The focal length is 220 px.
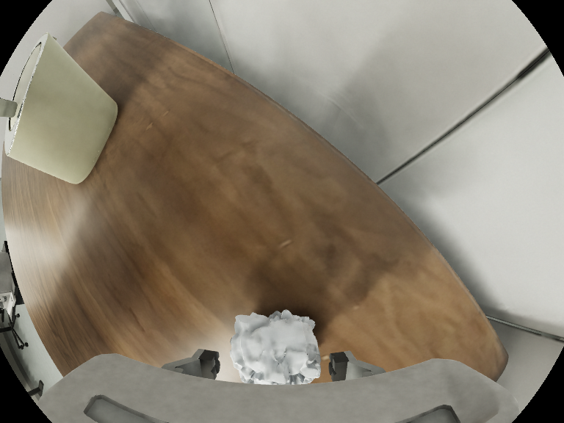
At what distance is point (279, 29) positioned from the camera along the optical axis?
201 mm

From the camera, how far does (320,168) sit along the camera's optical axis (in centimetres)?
19.1

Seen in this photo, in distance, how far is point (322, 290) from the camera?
17.7cm

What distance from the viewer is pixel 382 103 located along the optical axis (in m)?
0.188

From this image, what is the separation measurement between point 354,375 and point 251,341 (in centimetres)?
7.0

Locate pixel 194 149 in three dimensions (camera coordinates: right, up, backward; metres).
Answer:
(-0.087, 0.062, -0.198)

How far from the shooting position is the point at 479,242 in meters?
0.193

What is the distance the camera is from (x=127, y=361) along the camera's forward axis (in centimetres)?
7.4

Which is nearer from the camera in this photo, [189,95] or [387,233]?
[387,233]

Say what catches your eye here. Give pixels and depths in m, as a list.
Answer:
- crumpled paper [275, 358]: 0.114 m
- cream colored bin [64, 136]: 0.141 m

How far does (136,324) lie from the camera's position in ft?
0.576

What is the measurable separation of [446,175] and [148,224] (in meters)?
0.313

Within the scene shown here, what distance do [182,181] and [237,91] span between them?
0.373ft

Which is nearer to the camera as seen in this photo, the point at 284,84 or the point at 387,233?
the point at 387,233

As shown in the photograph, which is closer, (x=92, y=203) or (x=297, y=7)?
(x=297, y=7)

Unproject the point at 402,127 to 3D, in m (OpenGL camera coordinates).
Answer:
(0.126, 0.088, -0.188)

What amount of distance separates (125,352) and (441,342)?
366 millimetres

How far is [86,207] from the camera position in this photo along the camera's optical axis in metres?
0.196
